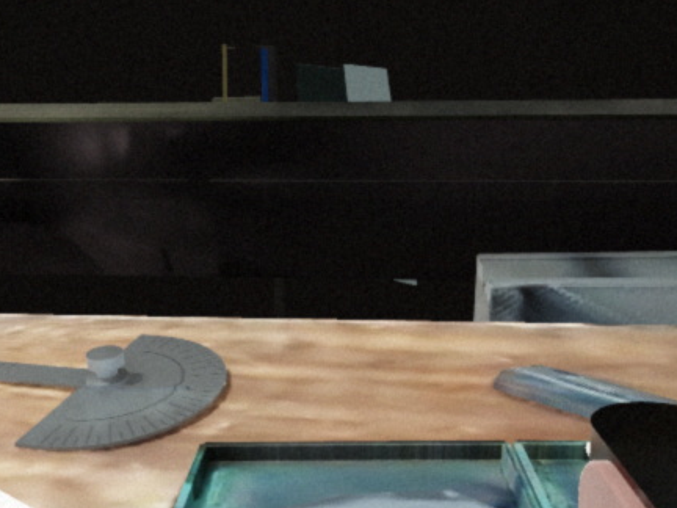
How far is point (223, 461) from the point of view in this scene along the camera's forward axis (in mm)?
221

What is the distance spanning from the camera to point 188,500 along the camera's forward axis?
197mm

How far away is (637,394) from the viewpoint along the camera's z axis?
0.863 ft

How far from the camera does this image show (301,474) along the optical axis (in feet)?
0.706

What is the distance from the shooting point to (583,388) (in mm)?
268

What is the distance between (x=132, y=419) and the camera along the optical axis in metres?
0.248

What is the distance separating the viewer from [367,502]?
19.4 centimetres

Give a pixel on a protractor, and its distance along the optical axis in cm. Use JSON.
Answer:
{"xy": [166, 377], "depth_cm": 27.9}
